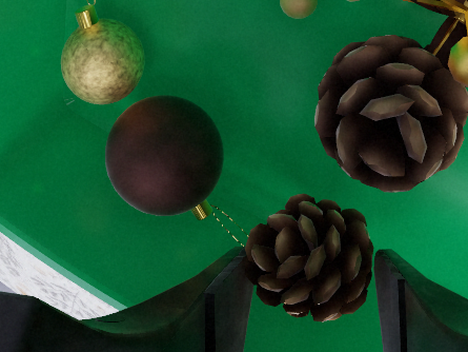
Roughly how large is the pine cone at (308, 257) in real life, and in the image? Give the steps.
True size ≈ 3.8 cm
Edge pixels: (247, 242), (372, 273)
Apparent size = √((372 - 247)² + (273 - 242)²) = 129 px
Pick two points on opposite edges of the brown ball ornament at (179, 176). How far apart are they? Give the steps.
True size ≈ 3.5 cm
Edge pixels: (167, 215), (203, 109)
Apparent size = √((203 - 167)² + (215 - 109)²) = 112 px
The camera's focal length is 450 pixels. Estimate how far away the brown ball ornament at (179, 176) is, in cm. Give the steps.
Distance = focal length · true size / apparent size = 450 · 3.5 / 112 = 14.1 cm
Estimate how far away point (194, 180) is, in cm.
13.2
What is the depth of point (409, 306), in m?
0.100
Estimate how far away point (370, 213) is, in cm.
16.1
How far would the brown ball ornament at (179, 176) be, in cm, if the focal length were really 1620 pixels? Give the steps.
Distance = focal length · true size / apparent size = 1620 · 3.5 / 112 = 50.6 cm
